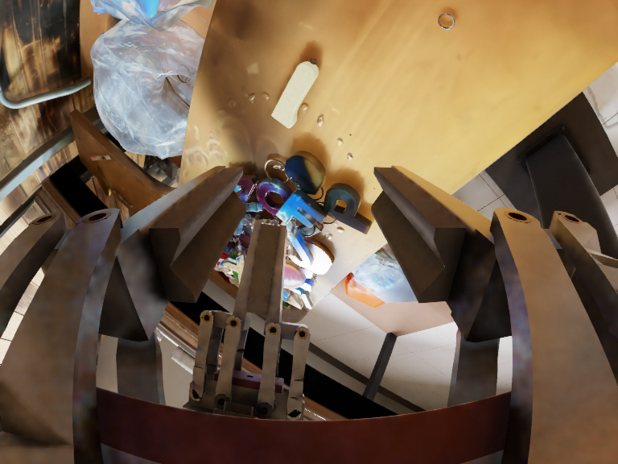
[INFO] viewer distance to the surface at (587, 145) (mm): 524
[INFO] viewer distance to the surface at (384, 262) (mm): 1025
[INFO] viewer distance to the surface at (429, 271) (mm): 62
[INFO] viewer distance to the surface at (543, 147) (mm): 605
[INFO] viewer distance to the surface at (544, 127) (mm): 583
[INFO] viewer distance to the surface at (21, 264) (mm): 28
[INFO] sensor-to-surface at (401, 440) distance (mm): 16
